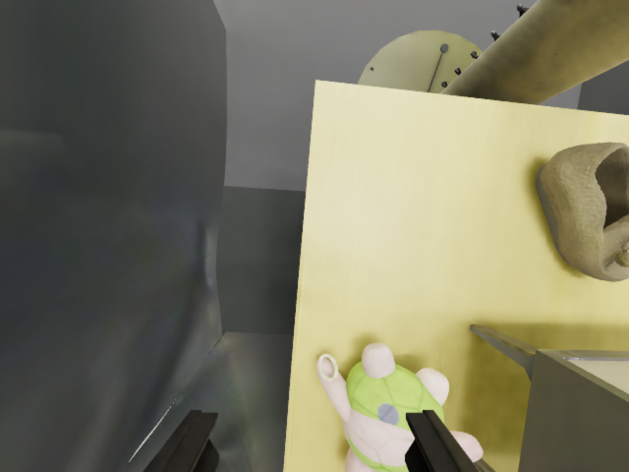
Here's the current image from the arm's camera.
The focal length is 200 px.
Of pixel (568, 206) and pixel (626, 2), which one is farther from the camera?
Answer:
Pixel (568, 206)
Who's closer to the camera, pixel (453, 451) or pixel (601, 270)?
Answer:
Pixel (453, 451)
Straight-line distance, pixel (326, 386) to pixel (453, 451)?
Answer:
33.9 cm
